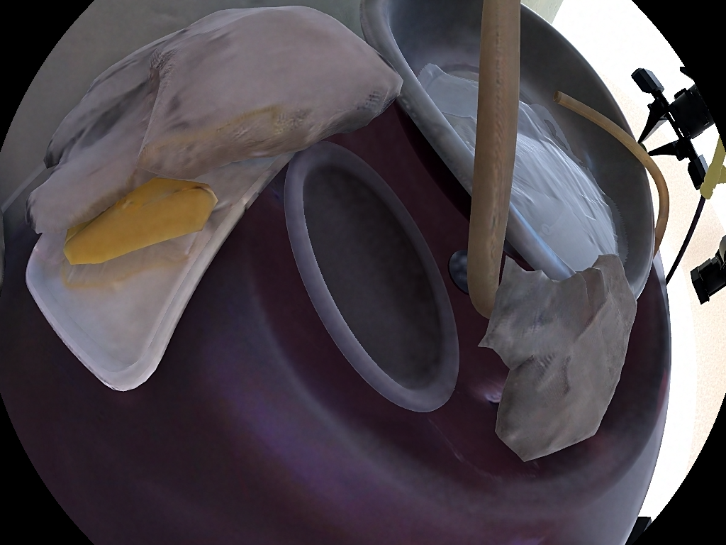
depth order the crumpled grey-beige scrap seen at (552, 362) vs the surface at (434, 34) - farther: The surface at (434, 34).
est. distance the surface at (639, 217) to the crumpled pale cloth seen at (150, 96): 16.8 in.
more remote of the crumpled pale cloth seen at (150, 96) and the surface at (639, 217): The surface at (639, 217).
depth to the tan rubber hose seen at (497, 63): 2.4 in.
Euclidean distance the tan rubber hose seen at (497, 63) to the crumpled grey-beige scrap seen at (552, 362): 4.3 in.
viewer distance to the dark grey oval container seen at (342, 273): 3.6 in.
